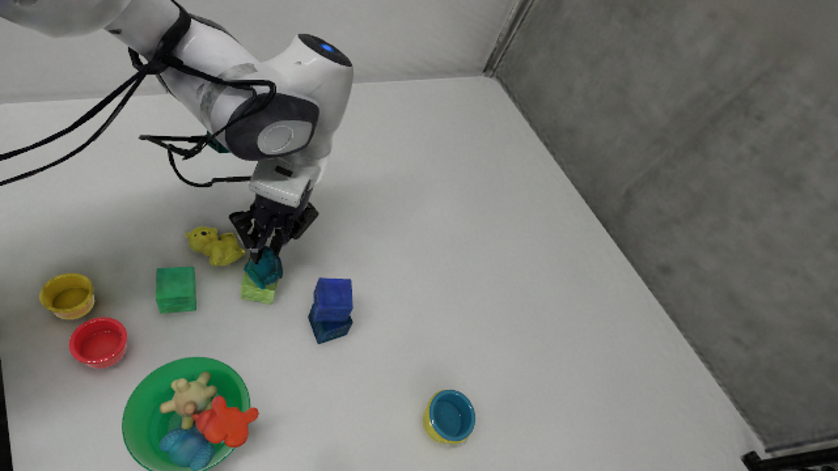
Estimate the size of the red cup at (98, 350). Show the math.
Actual size: about 7.1 cm
Endpoints: (98, 318), (98, 368)
Size in pixels = 368 - 318 = 50 px
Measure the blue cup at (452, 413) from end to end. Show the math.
Actual size: about 7.9 cm
Endpoints: (452, 389), (452, 440)
Size in pixels = 440 - 389 = 51 px
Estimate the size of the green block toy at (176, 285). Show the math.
Actual size: about 7.4 cm
Endpoints: (176, 266), (176, 312)
Size in pixels = 312 - 266 = 46 px
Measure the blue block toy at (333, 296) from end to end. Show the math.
Actual size: about 7.2 cm
Endpoints: (333, 279), (333, 321)
Size in pixels = 321 - 279 = 42 px
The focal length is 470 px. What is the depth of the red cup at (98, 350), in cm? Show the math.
Depth = focal length * actual size / size in pixels = 470 * 7.1 / 50 = 66.7 cm
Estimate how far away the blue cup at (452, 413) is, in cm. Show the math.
Depth = focal length * actual size / size in pixels = 470 * 7.9 / 51 = 72.8 cm
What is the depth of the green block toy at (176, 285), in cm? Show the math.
Depth = focal length * actual size / size in pixels = 470 * 7.4 / 46 = 75.6 cm
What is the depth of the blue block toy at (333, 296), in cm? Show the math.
Depth = focal length * actual size / size in pixels = 470 * 7.2 / 42 = 80.6 cm
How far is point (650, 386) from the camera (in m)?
0.99
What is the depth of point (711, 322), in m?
1.04
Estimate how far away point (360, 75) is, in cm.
120.2
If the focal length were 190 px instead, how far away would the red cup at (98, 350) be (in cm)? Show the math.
Depth = focal length * actual size / size in pixels = 190 * 7.1 / 50 = 27.0 cm
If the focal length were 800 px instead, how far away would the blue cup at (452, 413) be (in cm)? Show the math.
Depth = focal length * actual size / size in pixels = 800 * 7.9 / 51 = 123.9 cm
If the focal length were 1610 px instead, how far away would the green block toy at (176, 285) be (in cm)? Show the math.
Depth = focal length * actual size / size in pixels = 1610 * 7.4 / 46 = 259.0 cm
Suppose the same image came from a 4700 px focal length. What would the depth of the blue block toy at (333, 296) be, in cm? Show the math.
Depth = focal length * actual size / size in pixels = 4700 * 7.2 / 42 = 805.7 cm
